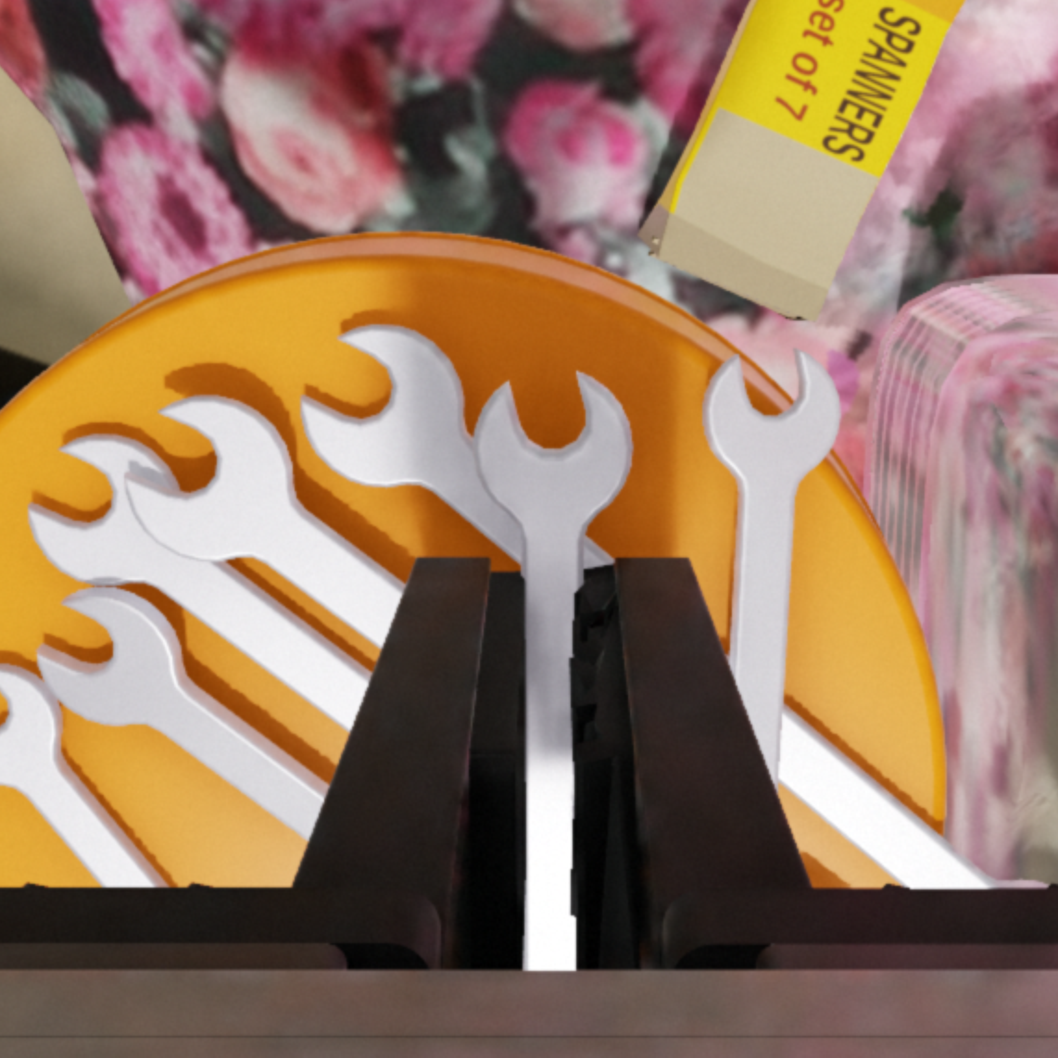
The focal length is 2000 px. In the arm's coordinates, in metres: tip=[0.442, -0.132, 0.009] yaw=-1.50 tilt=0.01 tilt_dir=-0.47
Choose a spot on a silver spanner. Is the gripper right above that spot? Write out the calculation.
Silver spanner: at (264, 512)
Going straight down, the gripper lands at: (551, 635)
Offset right in the image ≈ -0.028 m
Offset up in the image ≈ 0.014 m
Image right, in the arm's axes = (cos(yaw), sin(yaw)) = (cos(-1.50), sin(-1.50)) = (0.071, -0.997)
Image up, in the arm's axes = (-sin(yaw), cos(yaw)) = (0.997, 0.071)
Move = offset right * image right + offset up * image up = -0.028 * (0.071, -0.997) + 0.014 * (0.997, 0.071) = (0.012, 0.029) m
Goal = tip + move = (0.442, -0.132) + (0.012, 0.029) = (0.454, -0.103) m
Distance to move = sqrt(0.012^2 + 0.029^2) = 0.031 m
Lined up (within 0.02 m)? 0.031 >= 0.02, so no
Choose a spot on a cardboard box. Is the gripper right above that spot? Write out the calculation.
Cardboard box: at (845, 60)
Going straight down, the gripper lands at: (551, 635)
Offset right in the image ≈ 0.057 m
Offset up in the image ≈ 0.054 m
Image right, in the arm's axes = (cos(yaw), sin(yaw)) = (cos(-1.50), sin(-1.50)) = (0.071, -0.997)
Image up, in the arm's axes = (-sin(yaw), cos(yaw)) = (0.997, 0.071)
Move = offset right * image right + offset up * image up = 0.057 * (0.071, -0.997) + 0.054 * (0.997, 0.071) = (0.058, -0.053) m
Goal = tip + move = (0.442, -0.132) + (0.058, -0.053) = (0.500, -0.185) m
Distance to move = sqrt(0.058^2 + (-0.053)^2) = 0.079 m
Lined up (within 0.02 m)? 0.079 >= 0.02, so no
